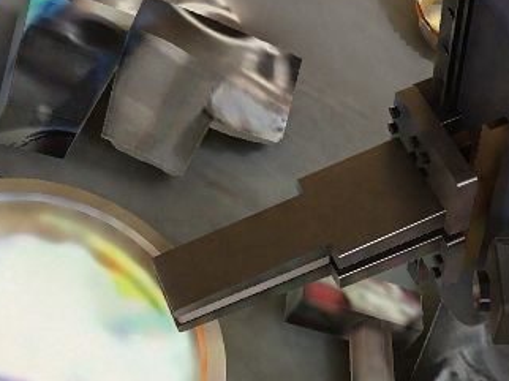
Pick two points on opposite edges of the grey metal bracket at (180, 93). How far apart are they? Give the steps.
True span ~ 15.0 cm
Edges: (9, 54), (287, 119)
Apparent span = sqrt((287 - 9)**2 + (119 - 54)**2) = 285 px
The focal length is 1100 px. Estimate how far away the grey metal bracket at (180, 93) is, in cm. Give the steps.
Depth = focal length * true span / apparent span = 1100 * 15.0 / 285 = 57.9 cm
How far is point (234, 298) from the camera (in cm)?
31.8
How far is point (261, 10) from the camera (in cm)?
70.6
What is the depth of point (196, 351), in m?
0.32
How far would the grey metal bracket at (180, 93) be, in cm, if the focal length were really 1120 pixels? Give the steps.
Depth = focal length * true span / apparent span = 1120 * 15.0 / 285 = 58.9 cm
